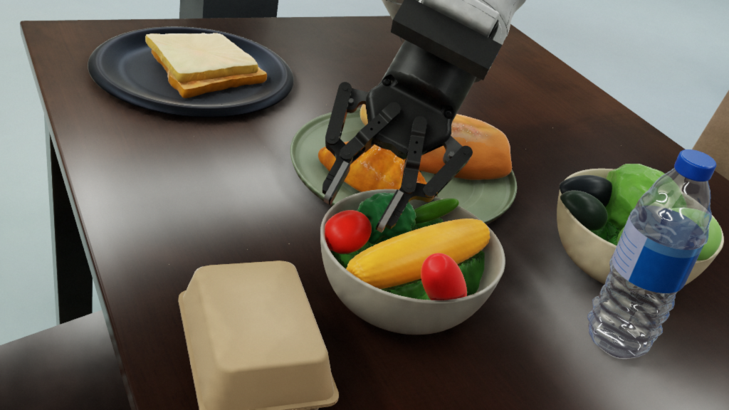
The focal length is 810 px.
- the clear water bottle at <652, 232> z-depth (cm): 66.3
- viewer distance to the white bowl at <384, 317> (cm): 68.2
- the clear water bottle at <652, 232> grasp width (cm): 6.3
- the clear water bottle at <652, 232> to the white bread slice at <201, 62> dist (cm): 61.5
